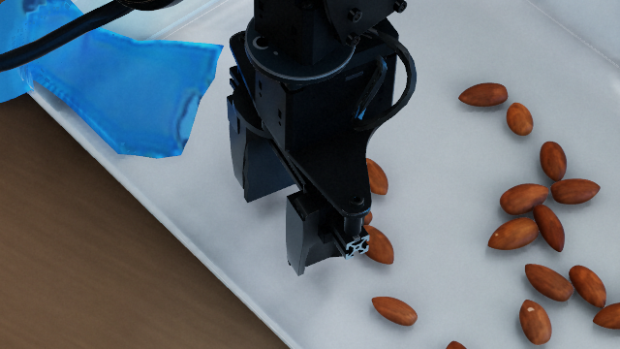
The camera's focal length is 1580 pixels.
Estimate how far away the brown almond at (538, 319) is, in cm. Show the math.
True size ≈ 1.2 cm
Edges: (522, 328), (548, 315)
Size in the image = √((548 - 522)² + (328 - 315)²) = 29 px
Depth = focal length · true size / size in the image = 1580 · 1.2 / 29 = 65.4 cm
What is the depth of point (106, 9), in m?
0.51
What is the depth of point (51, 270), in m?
0.65
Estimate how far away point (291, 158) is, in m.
0.59
